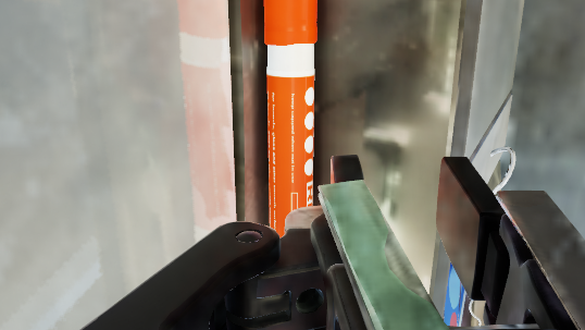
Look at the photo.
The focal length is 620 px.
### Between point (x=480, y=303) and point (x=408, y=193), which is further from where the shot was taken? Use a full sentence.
Of point (x=408, y=193) and point (x=480, y=303), the one with the larger depth is point (x=480, y=303).

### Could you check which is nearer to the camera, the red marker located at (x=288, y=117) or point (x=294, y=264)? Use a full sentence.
When the red marker located at (x=288, y=117) and point (x=294, y=264) are compared by distance to the camera, the closer is point (x=294, y=264).

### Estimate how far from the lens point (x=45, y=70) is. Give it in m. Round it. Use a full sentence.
Along the camera's viewing axis, point (x=45, y=70) is 0.14 meters out.

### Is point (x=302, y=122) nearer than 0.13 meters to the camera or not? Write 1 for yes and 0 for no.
0

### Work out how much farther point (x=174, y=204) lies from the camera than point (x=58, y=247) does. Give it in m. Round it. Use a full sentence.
In this image, point (x=174, y=204) is behind point (x=58, y=247) by roughly 0.04 meters.

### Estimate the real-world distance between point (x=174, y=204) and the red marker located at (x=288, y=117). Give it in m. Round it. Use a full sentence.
A string stretched from point (x=174, y=204) to the red marker located at (x=288, y=117) would measure 0.05 meters.

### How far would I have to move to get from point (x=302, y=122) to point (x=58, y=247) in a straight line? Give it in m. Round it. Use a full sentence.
Point (x=58, y=247) lies at a distance from point (x=302, y=122) of about 0.09 meters.

